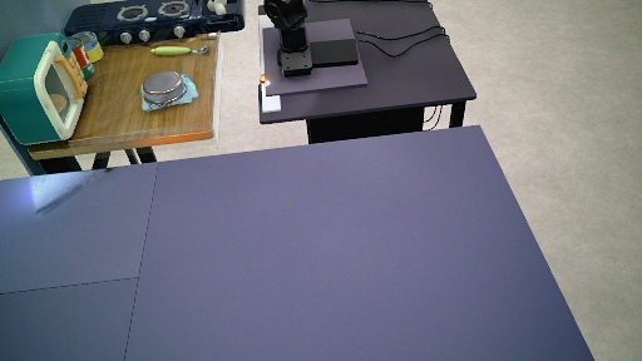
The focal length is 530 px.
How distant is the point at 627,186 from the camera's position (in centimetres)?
183.1

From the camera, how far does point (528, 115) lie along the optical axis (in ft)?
6.974

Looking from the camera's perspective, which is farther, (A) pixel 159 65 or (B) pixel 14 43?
(A) pixel 159 65

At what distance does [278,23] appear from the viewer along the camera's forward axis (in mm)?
1196

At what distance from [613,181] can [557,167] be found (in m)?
0.188

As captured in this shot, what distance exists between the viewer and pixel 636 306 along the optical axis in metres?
1.512

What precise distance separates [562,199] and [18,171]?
2053 mm

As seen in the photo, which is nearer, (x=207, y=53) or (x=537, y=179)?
(x=207, y=53)

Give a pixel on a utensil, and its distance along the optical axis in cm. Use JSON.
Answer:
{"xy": [162, 50], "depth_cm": 133.3}

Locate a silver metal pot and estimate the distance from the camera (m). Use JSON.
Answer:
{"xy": [163, 90], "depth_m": 1.168}

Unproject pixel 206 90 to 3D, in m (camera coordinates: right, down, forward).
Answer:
(-0.266, -0.208, 1.224)

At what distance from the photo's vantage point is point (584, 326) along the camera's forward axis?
58.26 inches

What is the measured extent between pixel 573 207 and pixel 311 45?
3.556 feet

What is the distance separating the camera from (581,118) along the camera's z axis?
6.870 ft

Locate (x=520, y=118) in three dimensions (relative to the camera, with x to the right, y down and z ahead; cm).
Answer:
(80.2, -24.9, 211.8)

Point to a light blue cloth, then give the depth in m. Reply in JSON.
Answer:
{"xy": [189, 97], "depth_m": 1.198}

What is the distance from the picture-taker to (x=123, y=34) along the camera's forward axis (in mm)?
1357

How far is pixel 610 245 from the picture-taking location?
1665 millimetres

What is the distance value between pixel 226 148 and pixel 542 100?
131.2cm

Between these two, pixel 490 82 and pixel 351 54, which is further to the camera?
pixel 490 82
